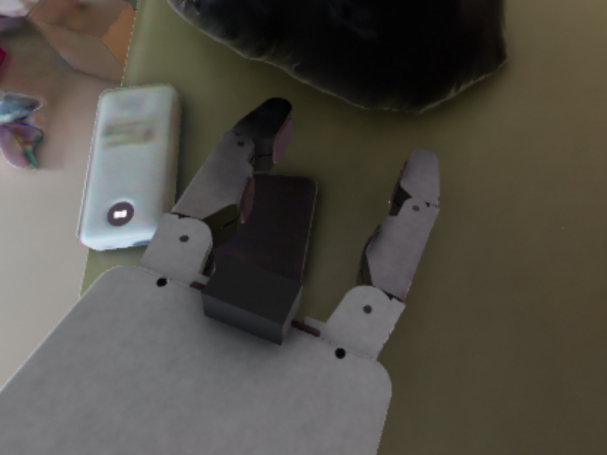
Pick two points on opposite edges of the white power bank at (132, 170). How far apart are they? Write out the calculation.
Real span ≈ 15.0 cm
Edge pixels: (120, 247), (147, 84)
Apparent span = sqrt((147 - 120)^2 + (247 - 84)^2) = 165 px
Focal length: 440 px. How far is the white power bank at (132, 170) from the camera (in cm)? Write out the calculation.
Depth = focal length * real span / apparent span = 440 * 15.0 / 165 = 40.0 cm
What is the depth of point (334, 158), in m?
0.400
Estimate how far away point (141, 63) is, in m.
0.453
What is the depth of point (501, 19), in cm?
40.2
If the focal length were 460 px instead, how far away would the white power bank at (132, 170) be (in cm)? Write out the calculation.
Depth = focal length * real span / apparent span = 460 * 15.0 / 165 = 41.8 cm
